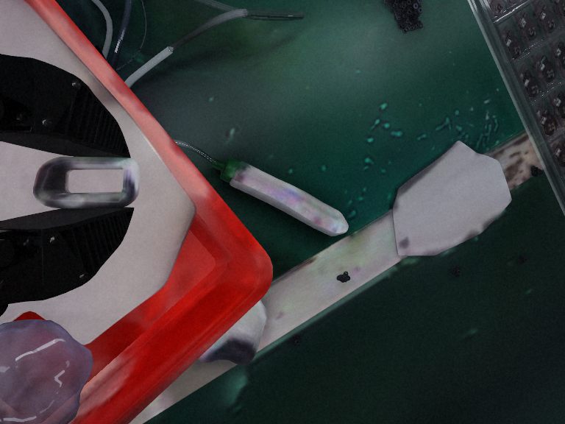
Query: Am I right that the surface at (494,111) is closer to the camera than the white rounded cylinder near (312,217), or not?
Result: no
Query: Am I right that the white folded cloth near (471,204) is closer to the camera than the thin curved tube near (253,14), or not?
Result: no
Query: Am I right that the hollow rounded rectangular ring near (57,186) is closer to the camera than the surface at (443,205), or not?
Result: yes
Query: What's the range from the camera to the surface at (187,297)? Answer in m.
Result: 0.271 m
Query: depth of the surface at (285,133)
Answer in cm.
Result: 35.2 cm
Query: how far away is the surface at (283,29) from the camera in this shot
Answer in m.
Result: 0.343 m
